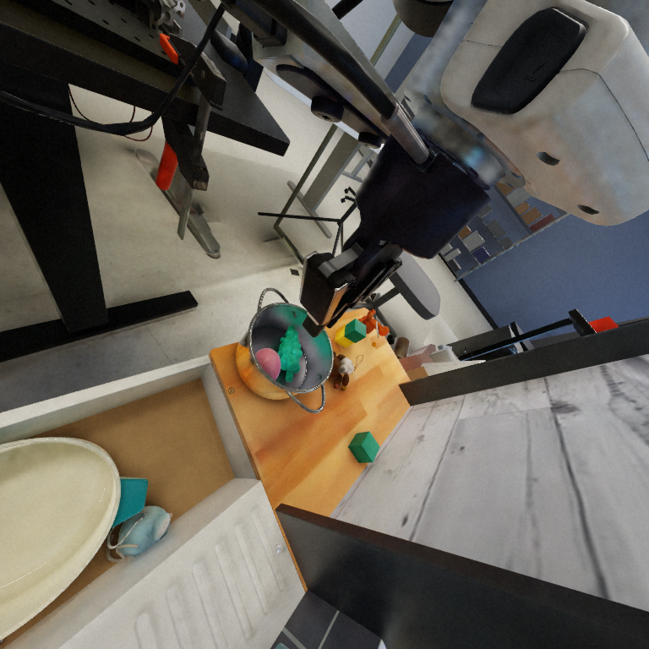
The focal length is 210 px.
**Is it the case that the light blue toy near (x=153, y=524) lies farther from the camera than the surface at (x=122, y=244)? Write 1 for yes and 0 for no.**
0

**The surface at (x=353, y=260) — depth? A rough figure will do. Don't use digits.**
Six inches.

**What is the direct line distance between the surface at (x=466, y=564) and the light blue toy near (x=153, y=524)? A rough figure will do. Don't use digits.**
Eleven inches.

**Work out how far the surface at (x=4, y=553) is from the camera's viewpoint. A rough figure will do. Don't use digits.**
Seven inches.

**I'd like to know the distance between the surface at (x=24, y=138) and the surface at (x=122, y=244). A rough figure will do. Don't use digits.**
Twenty-seven inches.

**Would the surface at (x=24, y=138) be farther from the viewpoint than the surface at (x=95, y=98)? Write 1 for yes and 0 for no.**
0

